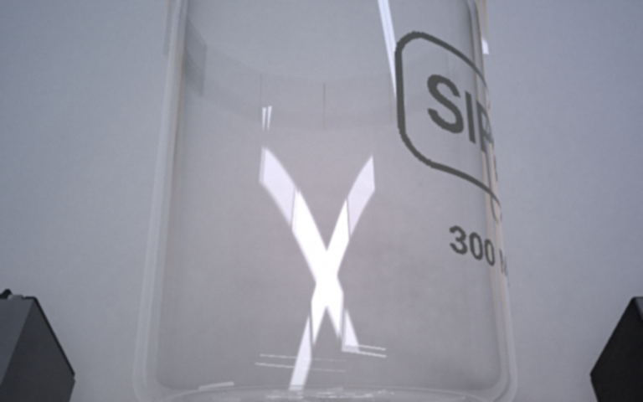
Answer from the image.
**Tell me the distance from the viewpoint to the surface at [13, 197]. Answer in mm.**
The surface at [13, 197] has a depth from the camera of 182 mm.

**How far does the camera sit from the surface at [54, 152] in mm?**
The distance from the camera to the surface at [54, 152] is 188 mm.

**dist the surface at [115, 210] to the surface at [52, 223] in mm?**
The straight-line distance between the surface at [115, 210] and the surface at [52, 223] is 17 mm.

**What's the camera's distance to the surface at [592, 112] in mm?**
The distance from the camera to the surface at [592, 112] is 193 mm.

